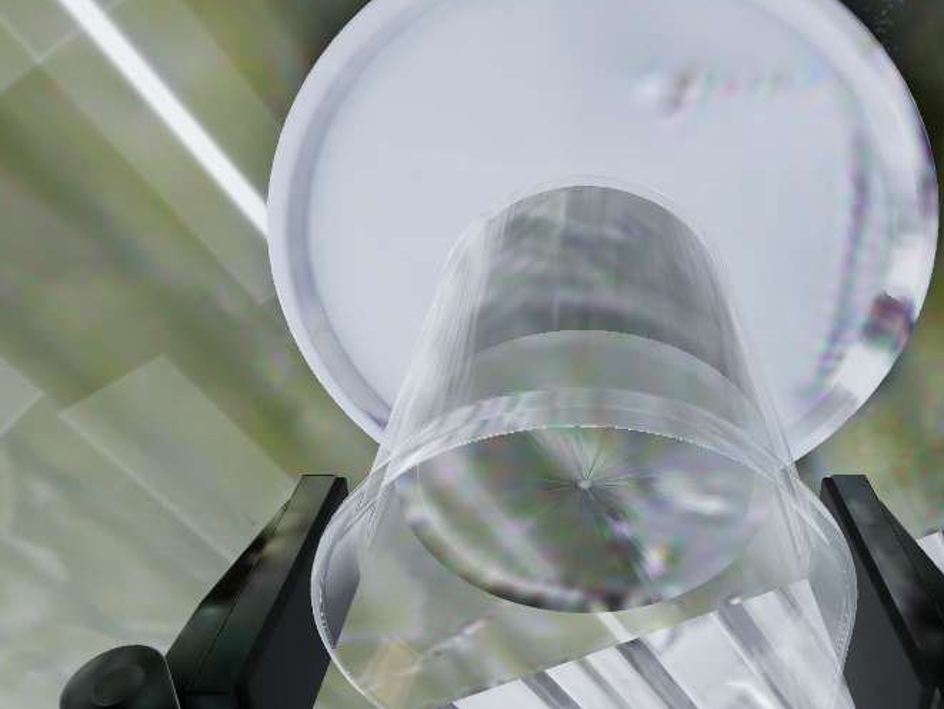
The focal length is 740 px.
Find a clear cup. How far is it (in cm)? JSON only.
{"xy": [576, 372], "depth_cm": 8.8}
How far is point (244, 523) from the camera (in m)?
0.24
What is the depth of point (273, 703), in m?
0.08
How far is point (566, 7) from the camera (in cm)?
14.8
